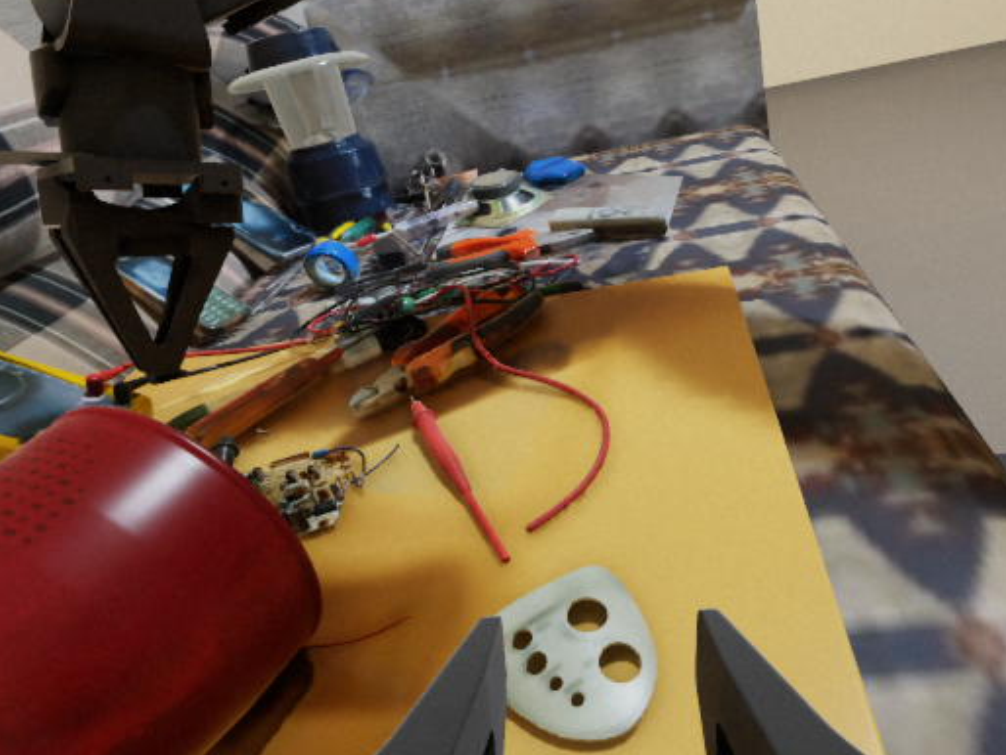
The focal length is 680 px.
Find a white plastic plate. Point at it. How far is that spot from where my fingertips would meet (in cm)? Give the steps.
Where the fingertips would meet: pixel (600, 644), depth ≈ 10.3 cm
White plastic plate: pixel (601, 720), depth ≈ 21.7 cm
Ahead = object depth - fingertip depth = 21.7 - 10.3 = 11.4 cm
Right of the fingertips ≈ 0.4 cm
Down from the fingertips ≈ 7.7 cm
Straight-line distance = sqrt(ahead^2 + right^2 + down^2) = sqrt(11.4^2 + 0.4^2 + 7.7^2) = 13.8 cm
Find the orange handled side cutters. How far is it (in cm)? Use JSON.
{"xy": [410, 360], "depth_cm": 43.9}
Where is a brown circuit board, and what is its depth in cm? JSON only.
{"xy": [314, 501], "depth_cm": 33.7}
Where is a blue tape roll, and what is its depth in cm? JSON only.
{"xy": [314, 270], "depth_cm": 64.0}
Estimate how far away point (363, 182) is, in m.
0.79
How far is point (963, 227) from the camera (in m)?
1.40
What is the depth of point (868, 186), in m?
1.69
